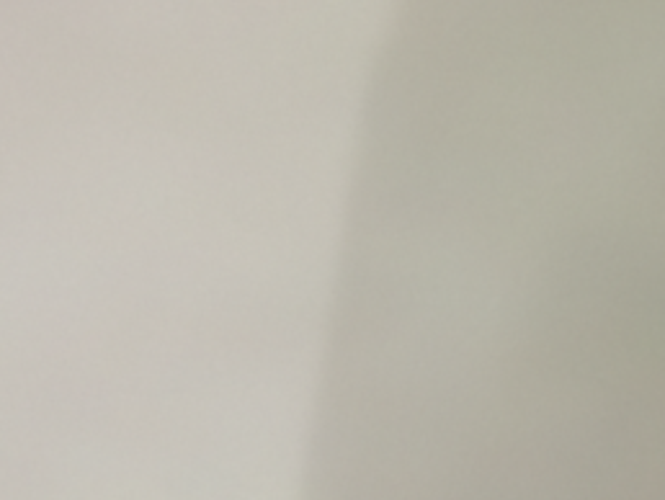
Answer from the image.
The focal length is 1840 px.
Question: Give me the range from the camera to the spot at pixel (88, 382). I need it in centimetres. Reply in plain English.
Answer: As far as I can tell, the spot at pixel (88, 382) is 17.3 cm from the camera.

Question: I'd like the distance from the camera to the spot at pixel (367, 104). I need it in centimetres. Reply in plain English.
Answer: The spot at pixel (367, 104) lies at roughly 15.7 cm from the camera.

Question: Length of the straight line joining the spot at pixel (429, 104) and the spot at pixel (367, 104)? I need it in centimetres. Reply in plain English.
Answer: The Euclidean distance from the spot at pixel (429, 104) to the spot at pixel (367, 104) measures 0.5 cm.

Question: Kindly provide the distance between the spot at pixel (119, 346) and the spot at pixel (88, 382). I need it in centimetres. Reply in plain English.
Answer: The vector from the spot at pixel (119, 346) to the spot at pixel (88, 382) has a length of 0.5 cm.

